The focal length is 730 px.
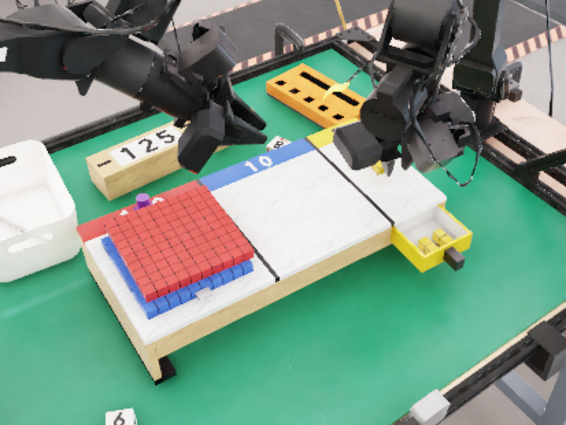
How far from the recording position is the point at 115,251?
0.927m

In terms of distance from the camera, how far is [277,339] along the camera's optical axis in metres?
0.950

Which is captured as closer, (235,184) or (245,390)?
(245,390)

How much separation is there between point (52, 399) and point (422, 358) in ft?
1.487

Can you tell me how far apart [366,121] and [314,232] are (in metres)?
0.199

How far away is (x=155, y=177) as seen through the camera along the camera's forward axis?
117.9cm

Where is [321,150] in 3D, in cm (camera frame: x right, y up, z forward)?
(5.8, 9.3, 108.6)

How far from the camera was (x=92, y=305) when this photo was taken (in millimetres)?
1002

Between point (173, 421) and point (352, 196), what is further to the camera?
point (352, 196)

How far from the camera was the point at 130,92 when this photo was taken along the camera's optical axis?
0.798 metres

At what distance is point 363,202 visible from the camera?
100.1cm

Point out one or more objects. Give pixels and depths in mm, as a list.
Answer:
- red square plate (208, 244): 912 mm
- white bin (33, 206): 1142 mm
- number bar (170, 137): 1185 mm
- long wooden block (143, 173): 1158 mm

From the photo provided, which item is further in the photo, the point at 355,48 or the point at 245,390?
the point at 355,48

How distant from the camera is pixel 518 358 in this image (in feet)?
3.023

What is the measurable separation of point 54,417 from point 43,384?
0.051 meters

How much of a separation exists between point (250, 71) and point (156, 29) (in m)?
0.617

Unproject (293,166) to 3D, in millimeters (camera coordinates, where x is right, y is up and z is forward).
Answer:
(17, 66, 1060)

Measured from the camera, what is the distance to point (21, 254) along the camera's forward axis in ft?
3.311
